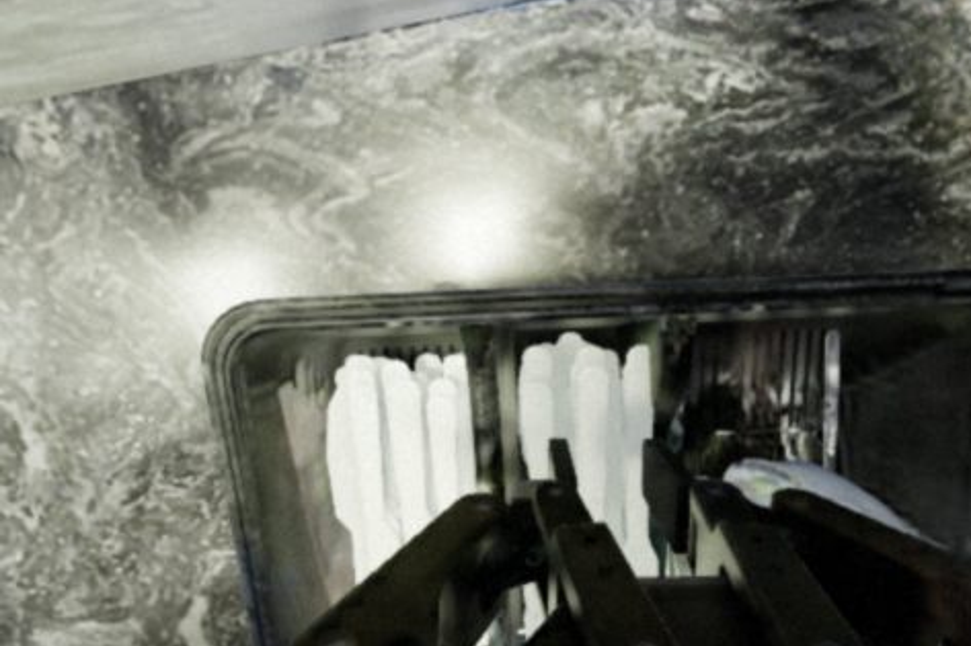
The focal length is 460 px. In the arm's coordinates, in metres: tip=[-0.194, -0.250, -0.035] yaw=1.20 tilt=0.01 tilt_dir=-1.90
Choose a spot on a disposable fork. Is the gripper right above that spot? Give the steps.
Disposable fork: pixel (588, 435)
Spot straight below the gripper: (592, 436)
Offset right in the image ~ -0.001 m
Offset up in the image ~ 0.001 m
Image right, in the arm's axes = (cos(yaw), sin(yaw)) = (cos(1.20), sin(1.20)) = (0.362, 0.932)
Image up, in the arm's axes = (-sin(yaw), cos(yaw)) = (-0.932, 0.362)
Move = offset right * image right + offset up * image up = -0.001 * (0.362, 0.932) + 0.001 * (-0.932, 0.362) = (-0.001, -0.001) m
New position = tip + move = (-0.194, -0.250) + (-0.001, -0.001) = (-0.195, -0.251) m
Distance to move = sqrt((-0.001)**2 + (-0.001)**2) = 0.001 m
Lined up (within 0.02 m)? 0.001 < 0.02, so yes
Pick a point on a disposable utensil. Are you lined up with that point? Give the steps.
Disposable utensil: pixel (448, 464)
Spot straight below the gripper: (592, 436)
Offset right in the image ~ -0.064 m
Offset up in the image ~ -0.021 m
Image right, in the arm's axes = (cos(yaw), sin(yaw)) = (cos(1.20), sin(1.20)) = (0.362, 0.932)
Image up, in the arm's axes = (-sin(yaw), cos(yaw)) = (-0.932, 0.362)
Move = offset right * image right + offset up * image up = -0.064 * (0.362, 0.932) + (-0.021) * (-0.932, 0.362) = (-0.004, -0.067) m
New position = tip + move = (-0.194, -0.250) + (-0.004, -0.067) = (-0.198, -0.317) m
Distance to move = sqrt((-0.004)**2 + (-0.067)**2) = 0.067 m
Lined up (within 0.02 m)? 0.067 >= 0.02, so no
